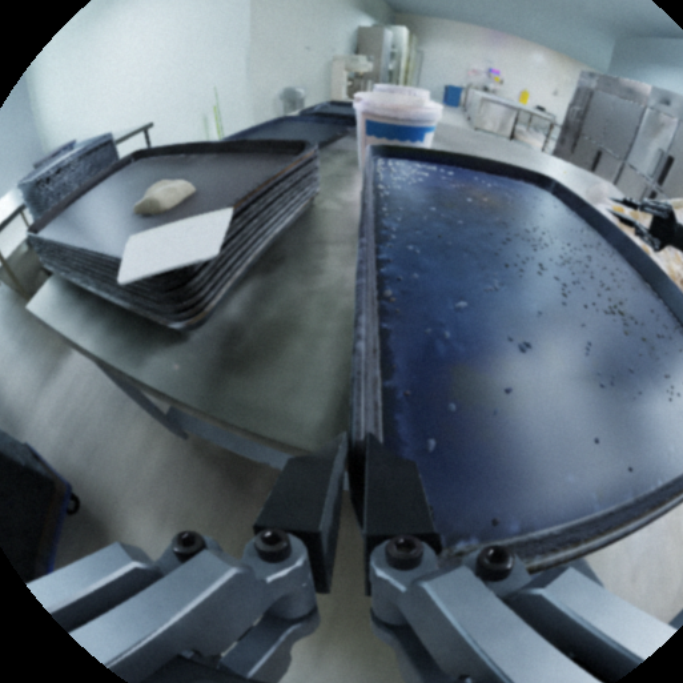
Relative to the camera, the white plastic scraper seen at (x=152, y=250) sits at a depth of 10 in.
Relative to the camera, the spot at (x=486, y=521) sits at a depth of 4 in.
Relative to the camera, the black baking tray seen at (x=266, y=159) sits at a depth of 19 in.
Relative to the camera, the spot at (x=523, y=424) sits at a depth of 5 in.
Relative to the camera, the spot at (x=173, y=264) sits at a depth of 9 in.
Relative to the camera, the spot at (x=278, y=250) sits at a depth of 17 in.
